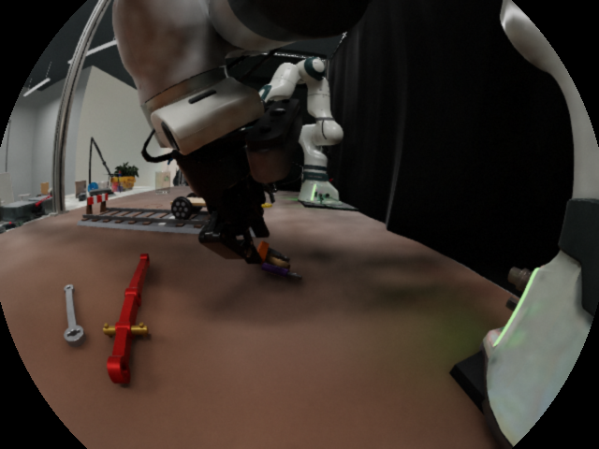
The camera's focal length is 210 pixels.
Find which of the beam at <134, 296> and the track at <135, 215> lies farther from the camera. The track is the farther one.
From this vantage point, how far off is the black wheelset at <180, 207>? It's roughly 41.2 cm from the lens.
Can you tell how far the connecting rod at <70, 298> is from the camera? It's roughly 12.0 cm from the lens.
